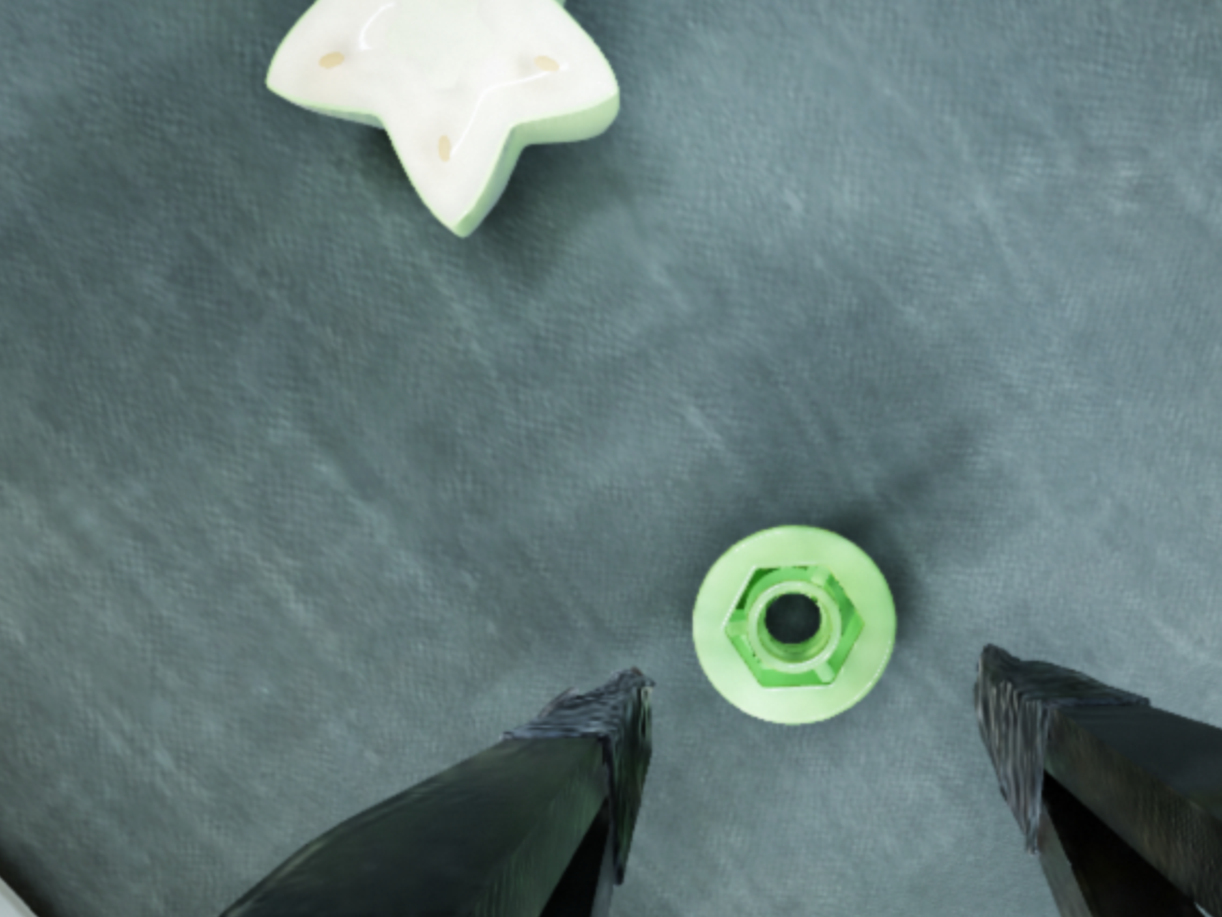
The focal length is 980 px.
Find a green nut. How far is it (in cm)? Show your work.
Pixel: (779, 676)
Edges: (693, 624), (894, 624)
Span in pixels = 894 - 693 = 201 px
Physical span ≈ 3.4 cm
Depth = focal length · physical span / span in pixels = 980 · 3.4 / 201 = 16.6 cm
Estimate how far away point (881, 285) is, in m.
0.169
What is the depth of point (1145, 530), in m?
0.176
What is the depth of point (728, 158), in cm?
16.5
